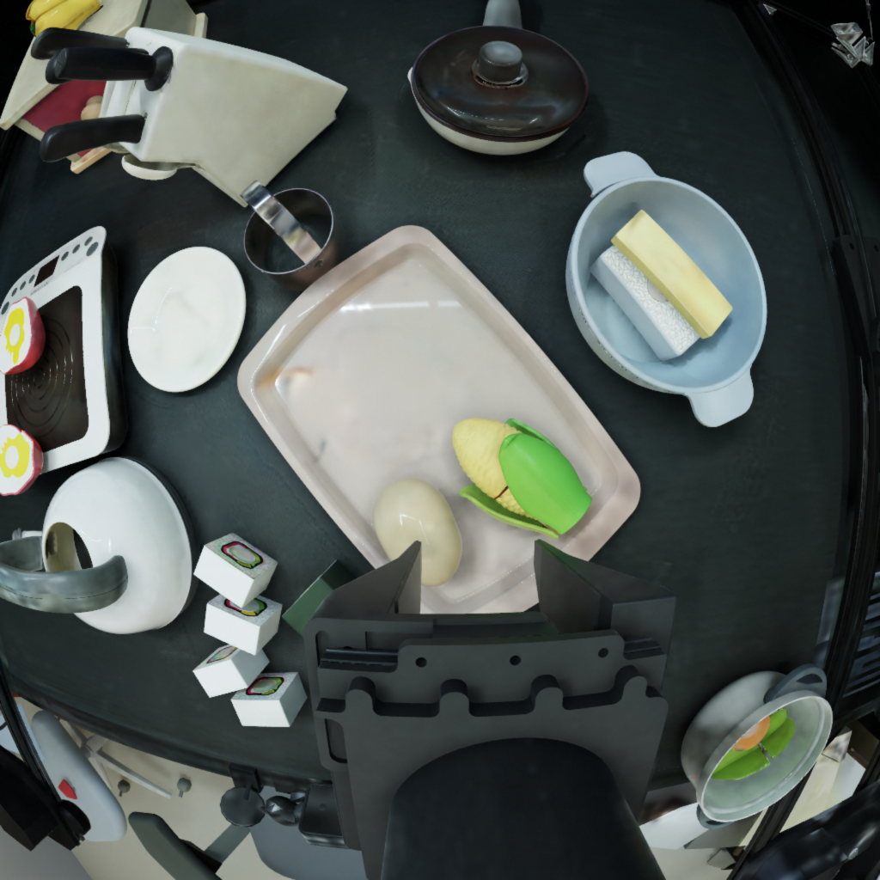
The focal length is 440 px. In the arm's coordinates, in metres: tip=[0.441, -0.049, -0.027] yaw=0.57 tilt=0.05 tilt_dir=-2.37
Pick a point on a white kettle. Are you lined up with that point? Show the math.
White kettle: pixel (120, 540)
Where the gripper would land: (474, 521)
Gap right in the image ≈ -0.203 m
Gap up in the image ≈ -0.010 m
Image right, in the arm's axes = (cos(yaw), sin(yaw)) = (cos(0.57), sin(0.57)) = (0.842, 0.540)
Image up, in the arm's axes = (-sin(yaw), cos(yaw)) = (-0.540, 0.842)
Move = gap right · image right + gap up · image up = -0.203 · (0.842, 0.540) + (-0.010) · (-0.540, 0.842) = (-0.166, -0.118) m
Target = tip + move = (0.441, -0.049) + (-0.166, -0.118) = (0.275, -0.167) m
Length of the move = √((-0.166)² + (-0.118)²) = 0.204 m
Lined up (within 0.02 m)? 0.204 ≥ 0.02, so no
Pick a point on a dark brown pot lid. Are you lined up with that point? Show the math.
Dark brown pot lid: pixel (493, 77)
Where the gripper would land: (474, 521)
Gap right in the image ≈ 0.014 m
Gap up in the image ≈ 0.262 m
Image right, in the arm's axes = (cos(yaw), sin(yaw)) = (cos(0.57), sin(0.57)) = (0.842, 0.540)
Image up, in the arm's axes = (-sin(yaw), cos(yaw)) = (-0.540, 0.842)
Move = gap right · image right + gap up · image up = 0.014 · (0.842, 0.540) + 0.262 · (-0.540, 0.842) = (-0.130, 0.228) m
Target = tip + move = (0.441, -0.049) + (-0.130, 0.228) = (0.311, 0.179) m
Length of the move = √((-0.130)² + 0.228²) = 0.262 m
Lined up (within 0.02 m)? 0.262 ≥ 0.02, so no
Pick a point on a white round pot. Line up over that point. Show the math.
White round pot: pixel (708, 746)
Where the gripper would land: (474, 521)
Gap right in the image ≈ 0.163 m
Gap up in the image ≈ -0.158 m
Image right, in the arm's axes = (cos(yaw), sin(yaw)) = (cos(0.57), sin(0.57)) = (0.842, 0.540)
Image up, in the arm's axes = (-sin(yaw), cos(yaw)) = (-0.540, 0.842)
Move = gap right · image right + gap up · image up = 0.163 · (0.842, 0.540) + (-0.158) · (-0.540, 0.842) = (0.223, -0.045) m
Target = tip + move = (0.441, -0.049) + (0.223, -0.045) = (0.664, -0.094) m
Length of the move = √(0.223² + (-0.045)²) = 0.227 m
Lined up before the move (within 0.02 m)? 0.227 ≥ 0.02, so no
